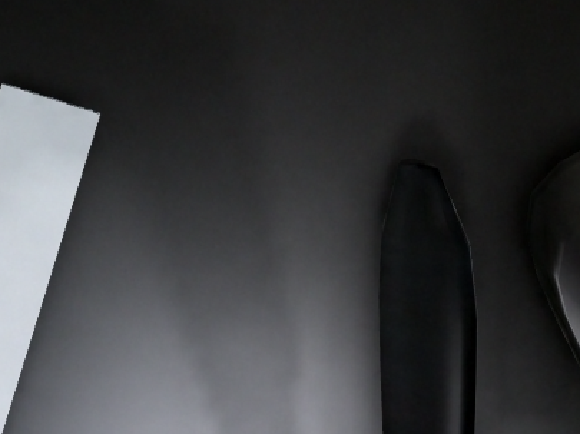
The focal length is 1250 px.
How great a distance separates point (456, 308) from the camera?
0.579 ft

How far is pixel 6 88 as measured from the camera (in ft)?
0.560

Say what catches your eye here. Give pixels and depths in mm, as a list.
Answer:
- black pen [431, 301]: 177 mm

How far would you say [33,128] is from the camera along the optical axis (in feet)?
0.569

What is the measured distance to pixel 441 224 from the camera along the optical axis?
0.570ft

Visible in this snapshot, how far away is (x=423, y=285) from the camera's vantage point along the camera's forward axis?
0.177 metres

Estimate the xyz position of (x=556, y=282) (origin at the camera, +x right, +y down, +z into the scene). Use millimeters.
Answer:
(39, 10, 181)

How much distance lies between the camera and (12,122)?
17.3cm

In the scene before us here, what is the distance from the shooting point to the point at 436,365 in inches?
7.13

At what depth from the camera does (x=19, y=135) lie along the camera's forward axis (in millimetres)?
174
